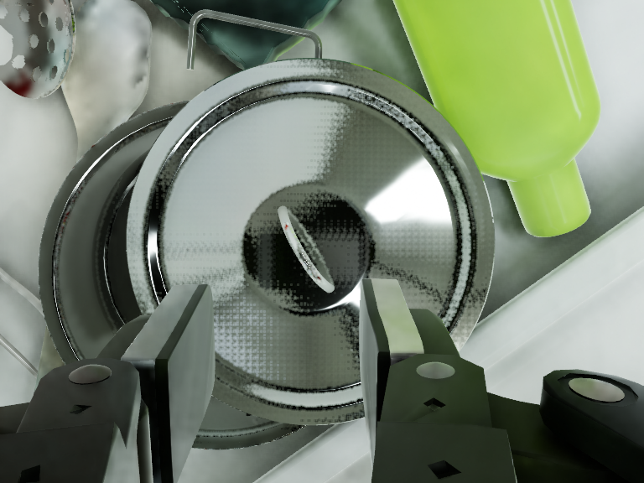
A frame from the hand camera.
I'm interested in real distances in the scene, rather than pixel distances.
[INFO] straight-line distance the spot at (269, 70) to the spot at (157, 19): 2.4 in.
[INFO] straight-line distance the spot at (214, 62) to the spot at (410, 400): 6.3 in.
[INFO] straight-line distance the spot at (18, 97) to the spot at (420, 264): 5.4 in.
[INFO] the spot at (157, 19) distance from viewpoint: 8.4 in.
